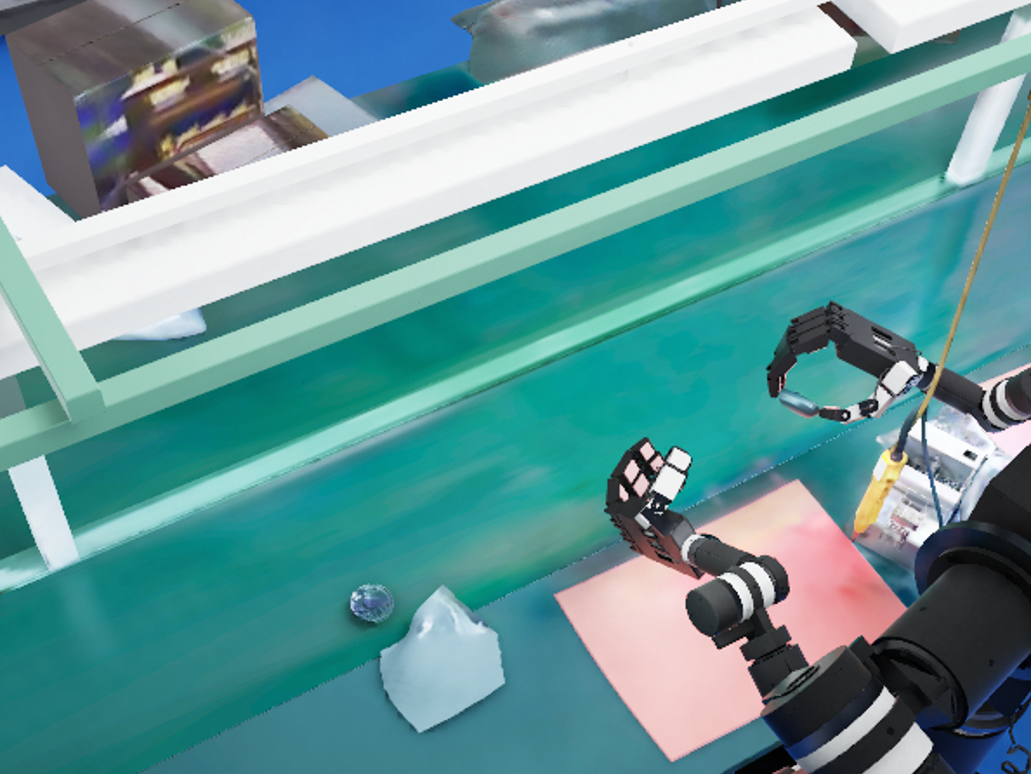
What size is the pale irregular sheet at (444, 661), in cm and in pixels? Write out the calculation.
Actual size: about 20.7 cm
Edges: (397, 709), (485, 621)
Size in pixels = sqrt((485 - 397)^2 + (709 - 621)^2) = 124 px
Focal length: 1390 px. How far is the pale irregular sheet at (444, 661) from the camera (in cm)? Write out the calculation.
Depth = focal length * actual size / size in pixels = 1390 * 20.7 / 124 = 232.0 cm
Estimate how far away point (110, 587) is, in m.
2.241
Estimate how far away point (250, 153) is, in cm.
263.9
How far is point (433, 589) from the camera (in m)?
2.283
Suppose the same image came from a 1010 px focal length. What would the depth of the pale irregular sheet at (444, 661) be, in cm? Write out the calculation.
Depth = focal length * actual size / size in pixels = 1010 * 20.7 / 124 = 168.6 cm
